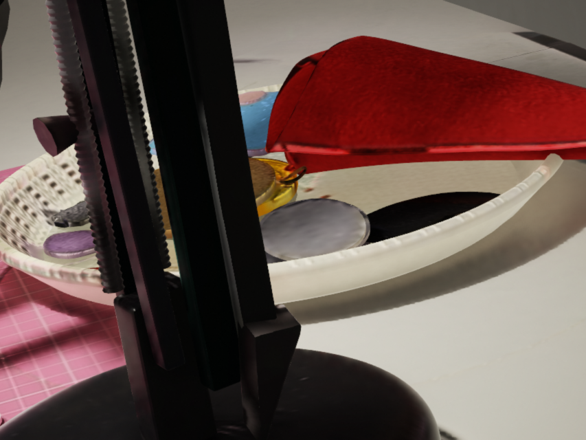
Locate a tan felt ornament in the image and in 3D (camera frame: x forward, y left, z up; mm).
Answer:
[262,190], at (651, 13, 13)

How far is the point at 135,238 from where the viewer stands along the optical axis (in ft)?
1.283

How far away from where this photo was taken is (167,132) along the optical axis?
386 mm

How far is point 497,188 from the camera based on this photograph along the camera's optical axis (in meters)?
0.661

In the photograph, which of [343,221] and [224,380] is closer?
[224,380]

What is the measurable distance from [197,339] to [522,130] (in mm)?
246

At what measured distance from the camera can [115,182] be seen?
388 mm

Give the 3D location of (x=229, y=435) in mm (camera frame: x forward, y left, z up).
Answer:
(427, 18, -59)

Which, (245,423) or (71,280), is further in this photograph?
(71,280)

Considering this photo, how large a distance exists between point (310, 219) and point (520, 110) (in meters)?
0.098

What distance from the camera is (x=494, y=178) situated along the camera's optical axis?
673 mm

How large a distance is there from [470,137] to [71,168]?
0.218 metres

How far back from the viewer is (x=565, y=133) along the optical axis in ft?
1.994

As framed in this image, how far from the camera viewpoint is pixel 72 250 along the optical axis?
66.1 centimetres

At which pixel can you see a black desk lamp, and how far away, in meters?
(184, 329), 0.417 meters

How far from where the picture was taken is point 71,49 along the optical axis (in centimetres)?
38.5

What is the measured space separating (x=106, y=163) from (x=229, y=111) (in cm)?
3.3

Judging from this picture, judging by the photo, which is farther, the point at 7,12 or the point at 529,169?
the point at 529,169

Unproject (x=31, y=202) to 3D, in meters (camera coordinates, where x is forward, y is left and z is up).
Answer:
(0.713, 0.120, 0.008)
